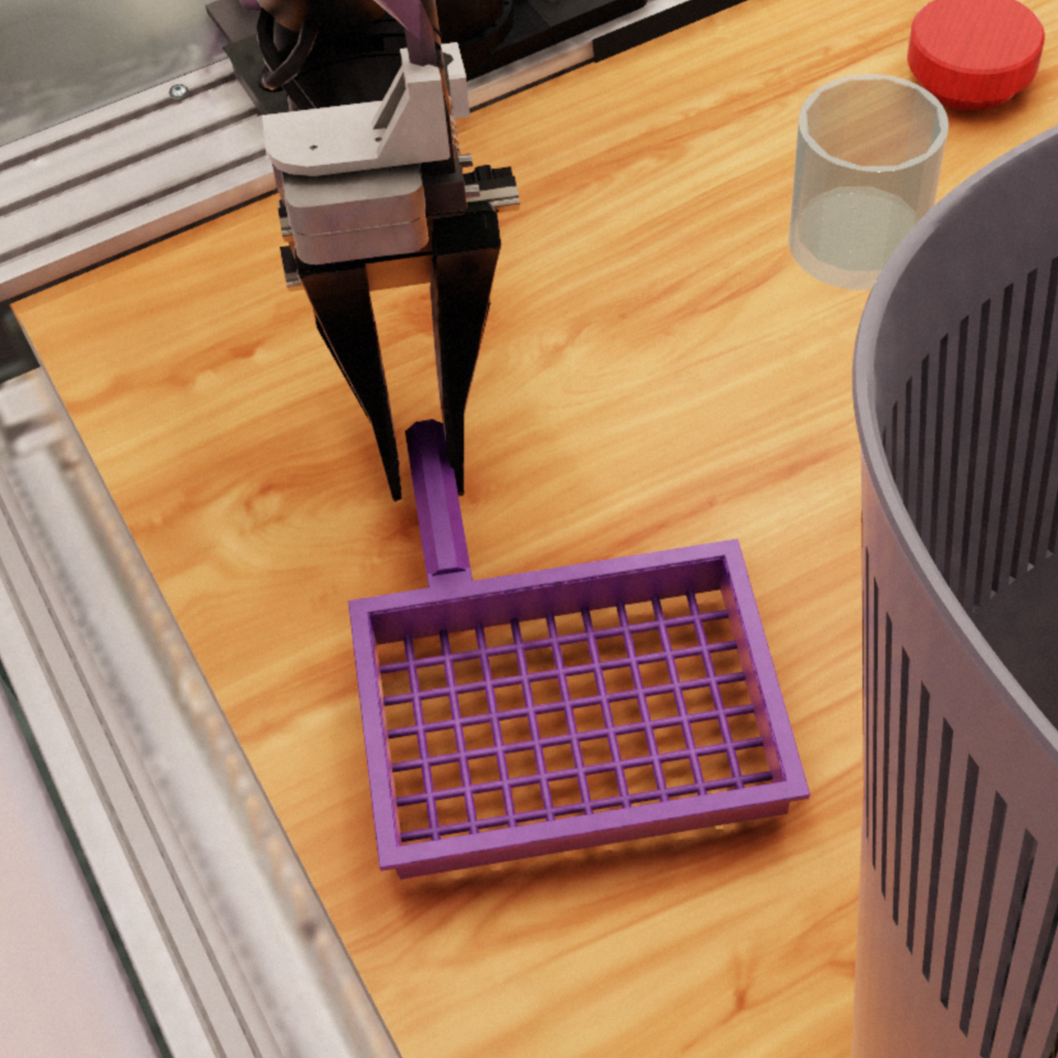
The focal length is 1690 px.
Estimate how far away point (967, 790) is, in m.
0.276
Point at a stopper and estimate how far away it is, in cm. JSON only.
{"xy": [971, 42], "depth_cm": 76.4}
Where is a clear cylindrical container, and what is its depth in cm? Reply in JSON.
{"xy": [854, 180], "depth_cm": 66.9}
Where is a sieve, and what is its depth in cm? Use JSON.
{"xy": [695, 567], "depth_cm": 60.8}
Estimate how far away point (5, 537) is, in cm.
72.7
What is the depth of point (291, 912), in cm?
56.9
